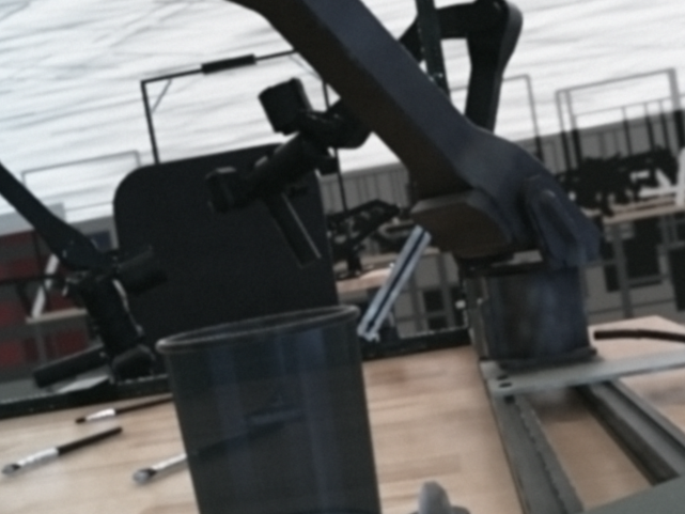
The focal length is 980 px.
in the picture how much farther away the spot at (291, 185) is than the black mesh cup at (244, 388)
around 104.5 centimetres
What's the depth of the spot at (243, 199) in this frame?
around 139.6 centimetres
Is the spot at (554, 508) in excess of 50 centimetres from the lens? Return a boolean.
false
